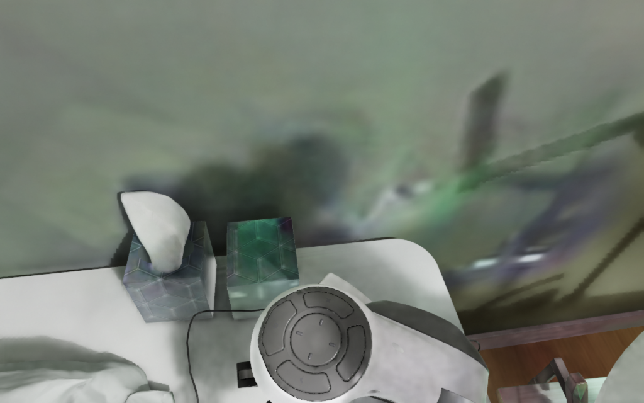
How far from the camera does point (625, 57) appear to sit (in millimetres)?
647

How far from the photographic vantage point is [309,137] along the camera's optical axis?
2.181 ft

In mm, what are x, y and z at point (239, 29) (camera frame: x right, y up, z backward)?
(-100, 209, -521)

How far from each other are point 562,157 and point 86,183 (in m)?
0.83

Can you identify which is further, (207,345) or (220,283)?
(220,283)

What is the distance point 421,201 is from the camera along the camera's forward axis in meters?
0.83

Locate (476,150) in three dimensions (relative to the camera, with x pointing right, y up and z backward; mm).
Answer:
(270, 90, -746)

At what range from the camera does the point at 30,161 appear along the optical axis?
615mm

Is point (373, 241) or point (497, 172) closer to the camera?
point (497, 172)

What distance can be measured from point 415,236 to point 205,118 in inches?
20.34

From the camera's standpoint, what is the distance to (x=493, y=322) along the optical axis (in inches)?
53.02

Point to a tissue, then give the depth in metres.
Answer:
[165, 228], 0.612 metres

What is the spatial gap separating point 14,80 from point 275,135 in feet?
1.10

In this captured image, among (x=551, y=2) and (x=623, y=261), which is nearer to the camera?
(x=551, y=2)

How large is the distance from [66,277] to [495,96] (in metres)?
0.81

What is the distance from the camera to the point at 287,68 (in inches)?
22.46

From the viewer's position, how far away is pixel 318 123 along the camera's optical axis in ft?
2.12

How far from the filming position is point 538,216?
3.063 ft
